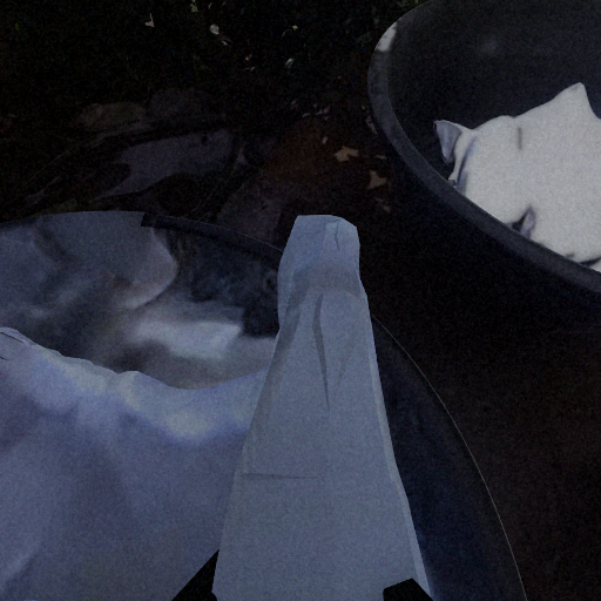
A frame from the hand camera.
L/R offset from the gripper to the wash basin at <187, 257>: left: 0.088 m
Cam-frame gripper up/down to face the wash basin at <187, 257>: up
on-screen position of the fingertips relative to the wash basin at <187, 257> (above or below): below
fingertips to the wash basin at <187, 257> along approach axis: 0.158 m
